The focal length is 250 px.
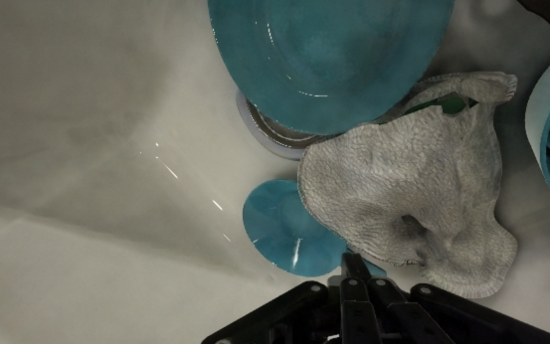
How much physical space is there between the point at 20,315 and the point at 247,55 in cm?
23.9

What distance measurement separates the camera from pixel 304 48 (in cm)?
18.6

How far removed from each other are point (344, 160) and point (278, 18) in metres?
0.111

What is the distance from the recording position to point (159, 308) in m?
0.226

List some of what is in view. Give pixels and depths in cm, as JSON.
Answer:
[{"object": "towel", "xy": [434, 165], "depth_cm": 13.6}]

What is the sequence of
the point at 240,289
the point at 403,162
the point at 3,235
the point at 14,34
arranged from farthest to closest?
the point at 240,289 → the point at 3,235 → the point at 14,34 → the point at 403,162

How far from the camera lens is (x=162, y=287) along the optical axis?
9.27 inches

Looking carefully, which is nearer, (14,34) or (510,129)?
(510,129)

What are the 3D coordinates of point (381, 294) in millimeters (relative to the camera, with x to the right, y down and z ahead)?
(46, 53, 101)

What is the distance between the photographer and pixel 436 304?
94 millimetres

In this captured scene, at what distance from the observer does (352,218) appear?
184mm

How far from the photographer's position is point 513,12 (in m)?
0.128

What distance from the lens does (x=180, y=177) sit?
29.2 cm

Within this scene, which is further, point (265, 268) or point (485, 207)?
point (265, 268)

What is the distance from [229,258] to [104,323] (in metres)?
0.114

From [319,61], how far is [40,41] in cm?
18.0

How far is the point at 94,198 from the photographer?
249 millimetres

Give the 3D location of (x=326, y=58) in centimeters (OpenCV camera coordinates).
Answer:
(3.9, -8.0, 18.2)
